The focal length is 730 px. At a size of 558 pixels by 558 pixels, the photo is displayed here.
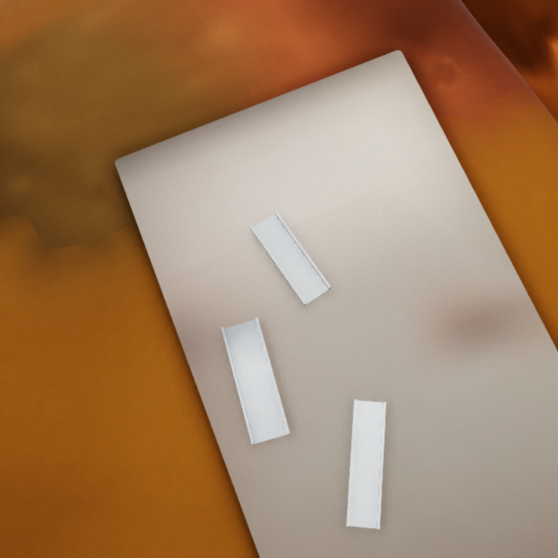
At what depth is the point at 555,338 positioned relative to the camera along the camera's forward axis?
382 mm

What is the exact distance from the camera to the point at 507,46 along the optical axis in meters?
0.443

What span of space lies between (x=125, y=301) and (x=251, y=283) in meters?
0.071

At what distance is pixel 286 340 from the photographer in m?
0.382

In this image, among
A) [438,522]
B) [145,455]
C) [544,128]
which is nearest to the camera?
[438,522]

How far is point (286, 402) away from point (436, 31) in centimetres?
23.8

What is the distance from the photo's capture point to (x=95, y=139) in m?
0.430

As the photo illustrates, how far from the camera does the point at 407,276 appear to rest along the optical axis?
0.387 meters

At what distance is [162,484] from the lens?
0.374 m

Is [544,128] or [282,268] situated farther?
[544,128]

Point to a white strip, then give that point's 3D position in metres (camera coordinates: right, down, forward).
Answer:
(255, 411), at (-0.012, 0.068, 0.371)

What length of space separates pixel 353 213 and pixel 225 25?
0.480ft

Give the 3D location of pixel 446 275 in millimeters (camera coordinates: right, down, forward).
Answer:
(89, -2, 386)

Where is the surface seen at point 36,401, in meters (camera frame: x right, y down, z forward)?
(-0.128, 0.065, 0.386)

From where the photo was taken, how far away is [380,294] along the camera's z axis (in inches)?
15.18

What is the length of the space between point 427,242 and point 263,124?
115 millimetres

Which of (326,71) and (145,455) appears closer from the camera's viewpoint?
(145,455)

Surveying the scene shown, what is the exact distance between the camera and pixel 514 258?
1.294 feet
